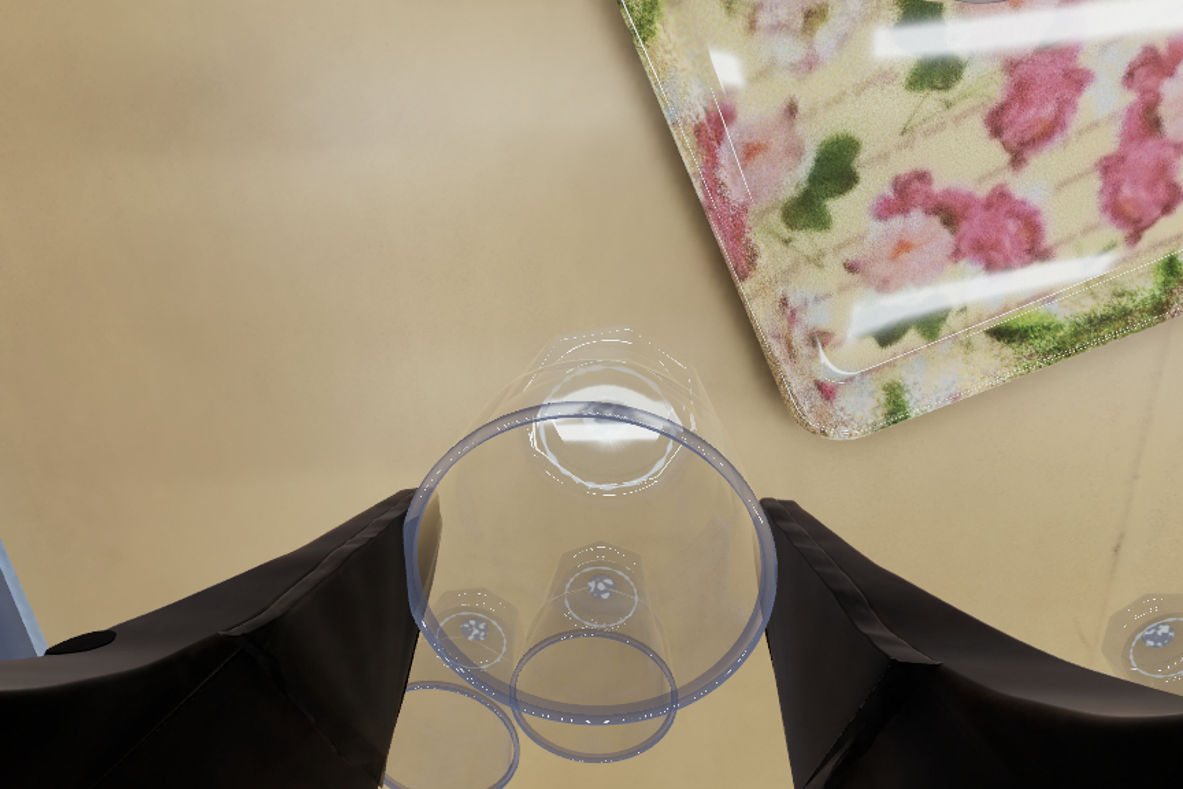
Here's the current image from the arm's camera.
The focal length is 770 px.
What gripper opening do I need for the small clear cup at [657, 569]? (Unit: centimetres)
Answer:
6.3 cm
